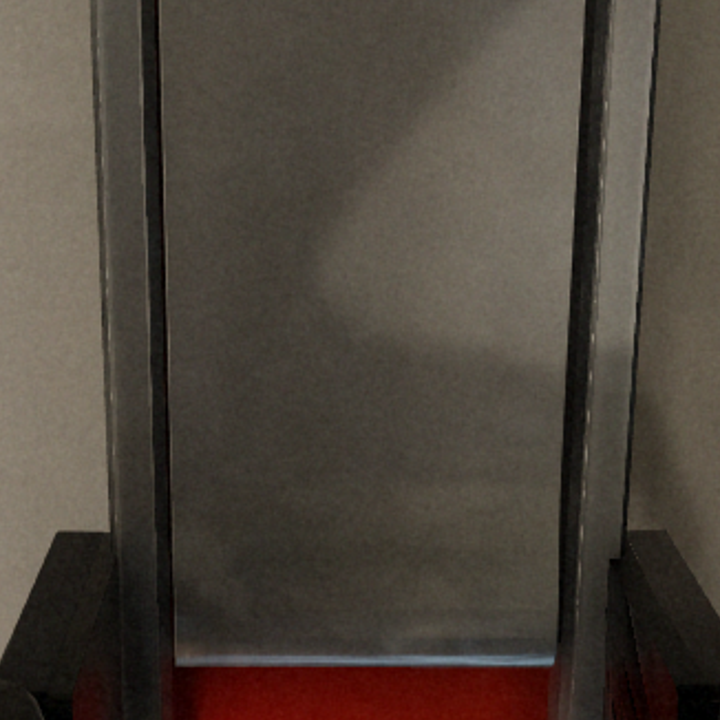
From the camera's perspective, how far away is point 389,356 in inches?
5.80

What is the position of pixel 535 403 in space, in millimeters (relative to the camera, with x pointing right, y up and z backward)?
(16, -4, -149)

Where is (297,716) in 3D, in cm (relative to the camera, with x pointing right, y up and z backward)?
(-0.6, -3.6, -16.1)

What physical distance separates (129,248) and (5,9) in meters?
0.08

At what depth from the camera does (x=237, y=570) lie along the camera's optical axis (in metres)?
0.15

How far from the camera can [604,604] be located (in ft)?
0.50

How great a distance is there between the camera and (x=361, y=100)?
141 mm

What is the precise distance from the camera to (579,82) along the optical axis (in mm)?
141

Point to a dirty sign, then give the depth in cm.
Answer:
(464, 62), 14.0 cm

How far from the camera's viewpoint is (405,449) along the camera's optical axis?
150 mm

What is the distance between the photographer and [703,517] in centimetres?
22.3

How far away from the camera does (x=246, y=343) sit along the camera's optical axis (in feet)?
0.48
